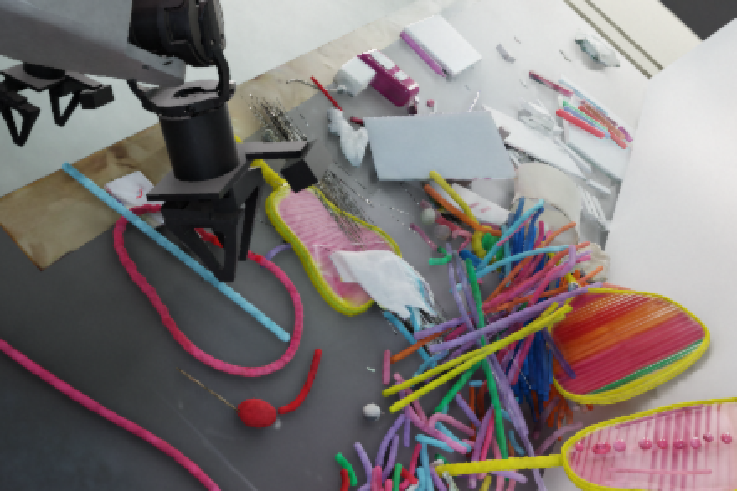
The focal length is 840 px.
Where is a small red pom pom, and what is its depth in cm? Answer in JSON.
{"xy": [258, 411], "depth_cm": 68.8}
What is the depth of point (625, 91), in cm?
199.3
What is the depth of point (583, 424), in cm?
91.5
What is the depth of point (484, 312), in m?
0.934
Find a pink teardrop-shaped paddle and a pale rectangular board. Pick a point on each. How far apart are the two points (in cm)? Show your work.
Pink teardrop-shaped paddle: at (659, 468), depth ~ 67.5 cm
Pale rectangular board: at (434, 148), depth ~ 109.1 cm
Offset across the image ~ 33.9 cm
Depth offset = 109.1 - 67.5 = 41.6 cm
Straight-line distance = sqrt(offset across the image**2 + depth offset**2) = sqrt(33.9**2 + 41.6**2) = 53.7 cm
